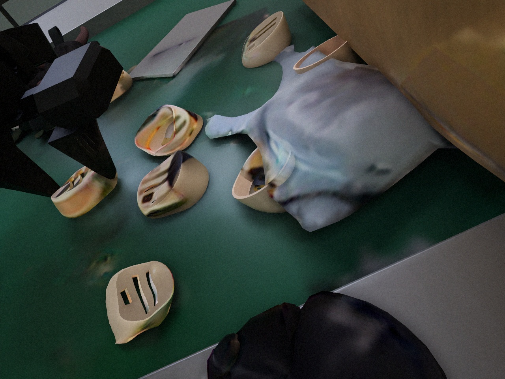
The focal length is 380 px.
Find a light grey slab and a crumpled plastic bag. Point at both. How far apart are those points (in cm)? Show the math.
Light grey slab: at (169, 52), depth ≈ 48.2 cm
Crumpled plastic bag: at (331, 135), depth ≈ 21.7 cm
Difference across the image ≈ 20.9 cm
Depth difference = 48.2 - 21.7 = 26.5 cm
Straight-line distance = sqrt(difference across the image^2 + depth difference^2) = sqrt(20.9^2 + 26.5^2) = 33.7 cm
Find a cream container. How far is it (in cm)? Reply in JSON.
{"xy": [81, 192], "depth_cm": 31.7}
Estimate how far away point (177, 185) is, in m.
0.28
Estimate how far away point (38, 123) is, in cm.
47.3
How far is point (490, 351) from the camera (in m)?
0.14
